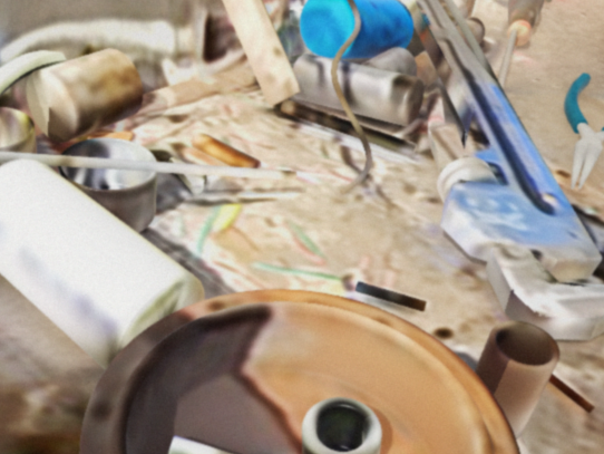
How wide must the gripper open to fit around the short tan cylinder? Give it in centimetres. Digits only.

4.8

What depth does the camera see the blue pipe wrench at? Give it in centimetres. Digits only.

45.5

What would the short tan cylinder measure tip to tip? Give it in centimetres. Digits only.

7.6

